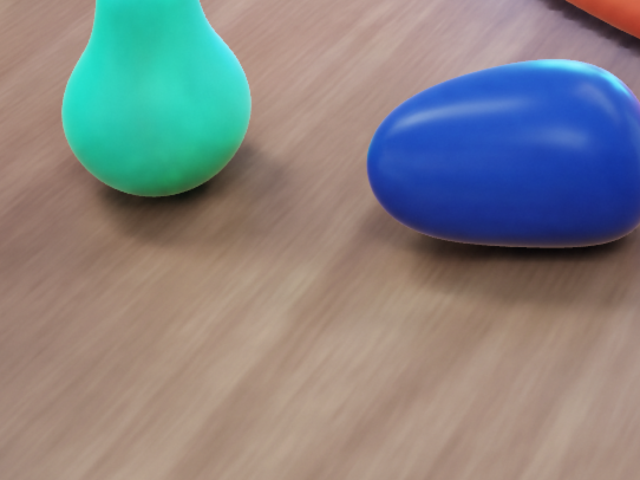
(1) Would the green toy pear at (139, 111) be more than 50 cm from the camera in this shot?
Solution: No.
(2) What depth does the camera see the point at (450, 227) at?
Solution: 24.6 cm.
(3) Let me know the depth of the point at (144, 364).
Solution: 24.0 cm.
(4) Distance of the green toy pear at (139, 111) relative to the point at (144, 364)?
Solution: 5.4 cm.
(5) Would you say the point at (7, 403) sits under 30 cm away from the camera?
Solution: Yes.
